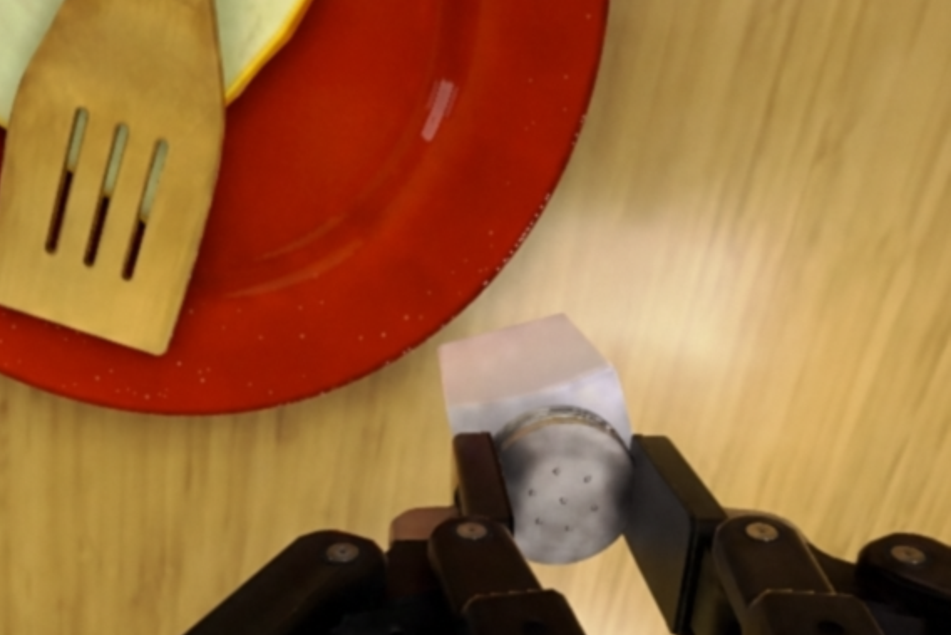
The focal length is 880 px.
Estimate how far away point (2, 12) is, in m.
0.247
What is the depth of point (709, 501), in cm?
14.1
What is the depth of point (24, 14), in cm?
24.8
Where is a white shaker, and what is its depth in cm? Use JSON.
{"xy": [531, 356], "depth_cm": 19.4}
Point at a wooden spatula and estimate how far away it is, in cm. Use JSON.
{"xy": [139, 10], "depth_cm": 24.2}
